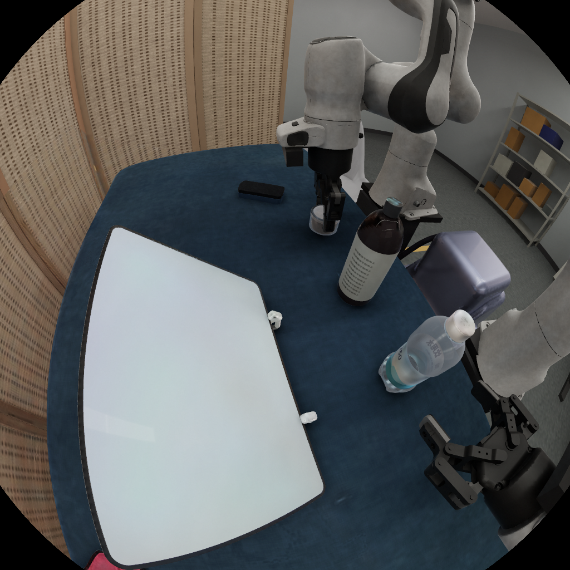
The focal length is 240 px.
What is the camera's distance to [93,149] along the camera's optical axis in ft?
2.235

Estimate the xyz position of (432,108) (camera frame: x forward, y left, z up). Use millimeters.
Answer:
(205, -186, 223)

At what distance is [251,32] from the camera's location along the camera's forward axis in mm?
609

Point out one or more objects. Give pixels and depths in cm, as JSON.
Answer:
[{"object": "clear water bottle", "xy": [421, 347], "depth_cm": 21.3}, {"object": "black eraser", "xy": [252, 193], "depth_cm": 54.2}, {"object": "whiteboard", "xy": [185, 377], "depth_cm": 17.8}]

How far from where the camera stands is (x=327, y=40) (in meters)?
0.187

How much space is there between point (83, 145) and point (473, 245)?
1427 mm

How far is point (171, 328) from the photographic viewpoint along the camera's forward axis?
7.76 inches

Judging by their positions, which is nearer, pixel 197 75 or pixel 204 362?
pixel 204 362

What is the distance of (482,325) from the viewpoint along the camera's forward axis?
1.160 ft

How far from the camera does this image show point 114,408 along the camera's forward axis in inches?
4.61

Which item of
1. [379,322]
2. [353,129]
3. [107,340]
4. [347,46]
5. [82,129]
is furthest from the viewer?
[82,129]

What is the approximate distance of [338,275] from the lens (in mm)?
427

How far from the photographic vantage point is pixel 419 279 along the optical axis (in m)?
0.608

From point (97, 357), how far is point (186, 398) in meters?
0.077

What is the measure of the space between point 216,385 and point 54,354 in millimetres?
355

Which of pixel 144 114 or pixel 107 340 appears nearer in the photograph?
pixel 107 340

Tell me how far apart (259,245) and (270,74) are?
1.010 m

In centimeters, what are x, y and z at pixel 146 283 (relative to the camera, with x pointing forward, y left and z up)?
(20.2, 13.2, 0.1)
